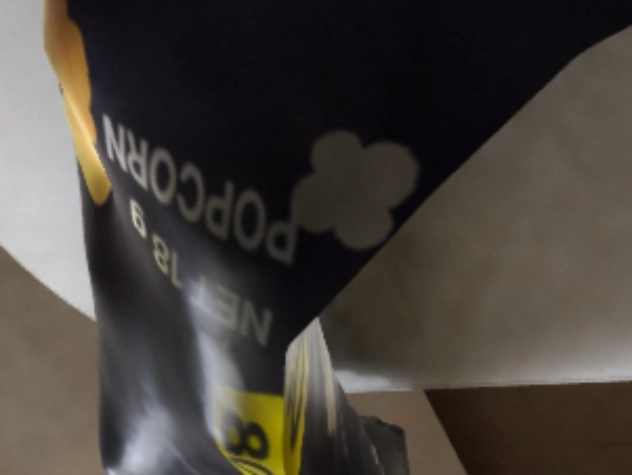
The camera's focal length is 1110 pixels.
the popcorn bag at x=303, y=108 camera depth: 0.133 m
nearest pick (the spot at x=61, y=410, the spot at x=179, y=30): the spot at x=179, y=30
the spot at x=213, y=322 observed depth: 0.152 m
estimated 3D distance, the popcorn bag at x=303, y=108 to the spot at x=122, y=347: 0.067 m
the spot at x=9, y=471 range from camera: 0.779 m
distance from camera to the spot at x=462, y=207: 0.218 m
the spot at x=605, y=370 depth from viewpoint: 0.232 m
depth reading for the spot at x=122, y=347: 0.182 m
